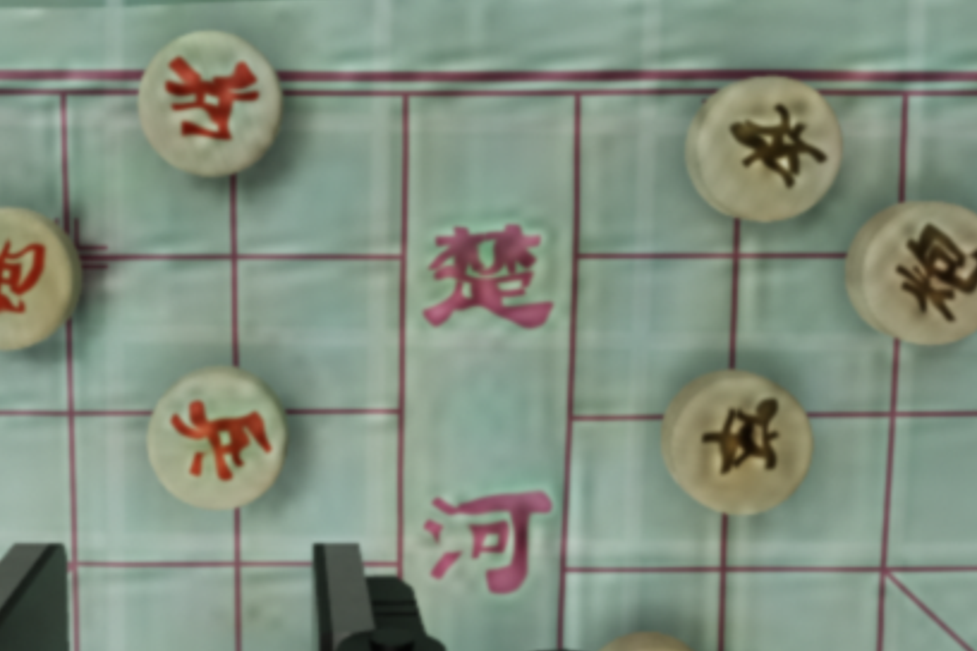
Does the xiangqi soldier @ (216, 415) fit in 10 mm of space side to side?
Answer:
no
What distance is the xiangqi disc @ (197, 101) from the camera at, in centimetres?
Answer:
20.9 cm
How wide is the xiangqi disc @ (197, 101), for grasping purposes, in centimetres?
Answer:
2.5 cm
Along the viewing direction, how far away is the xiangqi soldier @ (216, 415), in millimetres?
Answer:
214 mm
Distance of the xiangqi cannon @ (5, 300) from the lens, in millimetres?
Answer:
213 mm
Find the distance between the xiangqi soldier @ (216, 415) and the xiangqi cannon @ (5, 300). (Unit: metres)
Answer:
0.042 m
